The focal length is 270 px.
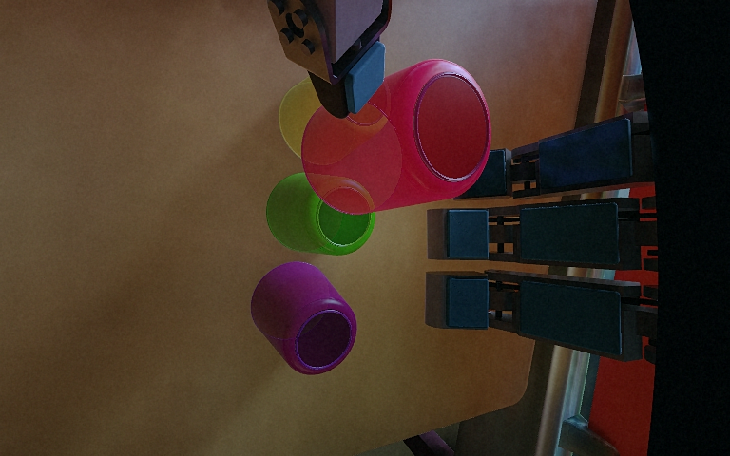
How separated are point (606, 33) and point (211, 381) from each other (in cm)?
86.7

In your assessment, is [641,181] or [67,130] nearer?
[641,181]

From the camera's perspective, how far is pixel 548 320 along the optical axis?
107mm

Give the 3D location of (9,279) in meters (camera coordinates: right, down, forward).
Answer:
(-0.226, 0.033, 0.168)

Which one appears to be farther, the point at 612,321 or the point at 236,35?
the point at 236,35

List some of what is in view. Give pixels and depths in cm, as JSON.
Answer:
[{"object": "pink plastic cup", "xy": [377, 162], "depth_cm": 11.0}, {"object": "purple plastic cup", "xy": [291, 296], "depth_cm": 19.8}]

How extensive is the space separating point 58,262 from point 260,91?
0.191 m

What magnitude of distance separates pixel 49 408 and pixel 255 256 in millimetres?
164

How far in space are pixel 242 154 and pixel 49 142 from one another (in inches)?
4.50

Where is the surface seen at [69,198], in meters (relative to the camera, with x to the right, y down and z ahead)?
(-0.199, -0.020, 0.179)

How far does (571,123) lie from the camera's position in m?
0.500

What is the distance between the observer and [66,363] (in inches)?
7.27

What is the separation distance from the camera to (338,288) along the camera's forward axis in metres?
0.285

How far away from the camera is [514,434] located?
55.9 centimetres

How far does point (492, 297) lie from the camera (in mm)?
126

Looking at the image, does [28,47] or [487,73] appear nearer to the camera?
[28,47]

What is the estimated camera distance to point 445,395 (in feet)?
1.269

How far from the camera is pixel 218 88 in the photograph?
21.5 centimetres
